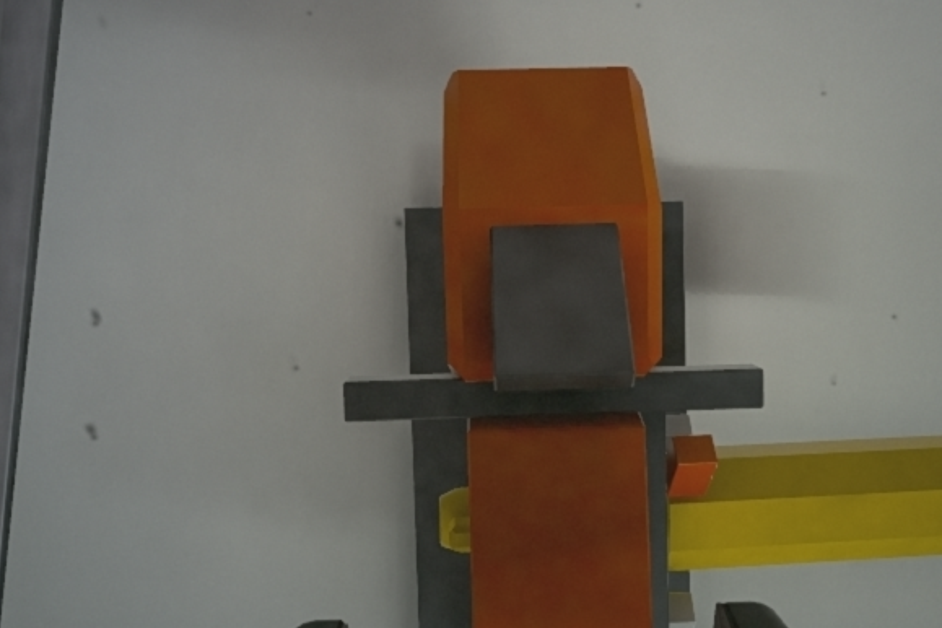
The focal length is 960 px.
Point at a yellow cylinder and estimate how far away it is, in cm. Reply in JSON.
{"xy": [897, 480], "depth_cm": 15.2}
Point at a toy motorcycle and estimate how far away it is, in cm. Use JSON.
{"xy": [563, 607], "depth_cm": 11.8}
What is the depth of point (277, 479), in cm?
20.1
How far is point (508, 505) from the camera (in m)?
0.118
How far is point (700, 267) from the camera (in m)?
0.202
